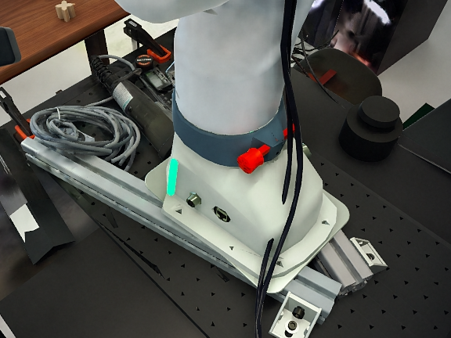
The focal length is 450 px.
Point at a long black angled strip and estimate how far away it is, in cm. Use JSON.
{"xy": [12, 170], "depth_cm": 64.4}
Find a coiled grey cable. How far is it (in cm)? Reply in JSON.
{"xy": [123, 125], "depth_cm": 66.6}
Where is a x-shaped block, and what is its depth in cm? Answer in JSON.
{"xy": [62, 8], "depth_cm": 82.2}
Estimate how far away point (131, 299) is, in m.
0.544
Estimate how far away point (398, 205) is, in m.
0.622
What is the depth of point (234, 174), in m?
0.465
